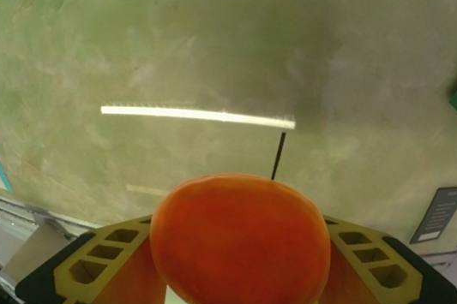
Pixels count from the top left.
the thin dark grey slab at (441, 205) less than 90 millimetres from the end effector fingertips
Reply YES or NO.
NO
